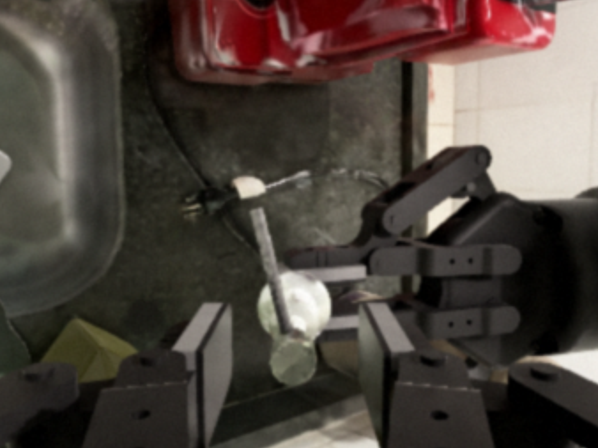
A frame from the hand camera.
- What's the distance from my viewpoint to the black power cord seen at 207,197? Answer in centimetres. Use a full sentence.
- The camera sees the black power cord seen at 207,197 at a depth of 53.1 cm.
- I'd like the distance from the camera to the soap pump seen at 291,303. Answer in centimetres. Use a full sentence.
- The soap pump seen at 291,303 is at a depth of 18.0 cm.
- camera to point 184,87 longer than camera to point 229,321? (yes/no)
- yes
